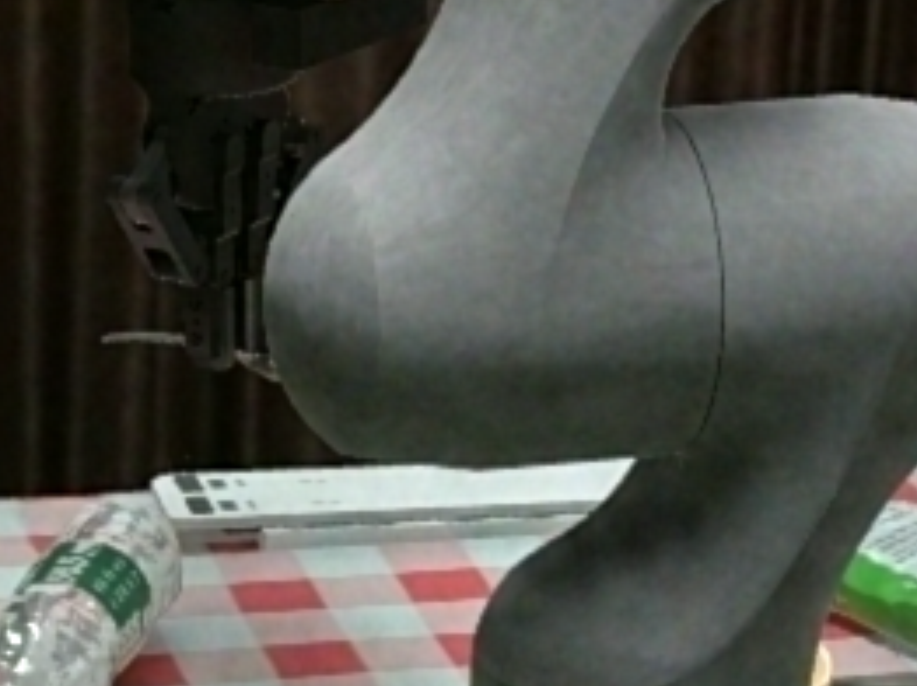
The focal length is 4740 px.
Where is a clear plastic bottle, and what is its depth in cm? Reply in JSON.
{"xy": [103, 572], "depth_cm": 206.8}
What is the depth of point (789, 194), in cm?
146.8
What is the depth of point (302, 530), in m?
2.24
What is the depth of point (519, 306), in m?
1.45
